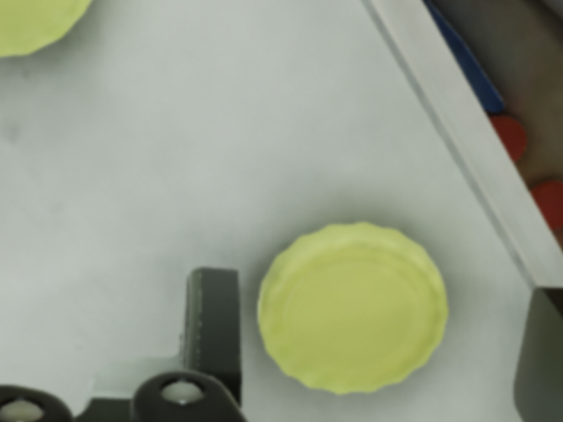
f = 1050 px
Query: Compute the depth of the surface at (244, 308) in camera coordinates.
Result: 185 mm
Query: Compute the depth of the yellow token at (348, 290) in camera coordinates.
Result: 177 mm
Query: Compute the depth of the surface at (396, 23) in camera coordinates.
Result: 168 mm
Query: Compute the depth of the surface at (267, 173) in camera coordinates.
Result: 172 mm
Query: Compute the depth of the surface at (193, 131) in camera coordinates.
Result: 168 mm
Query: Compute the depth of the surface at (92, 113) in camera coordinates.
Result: 166 mm
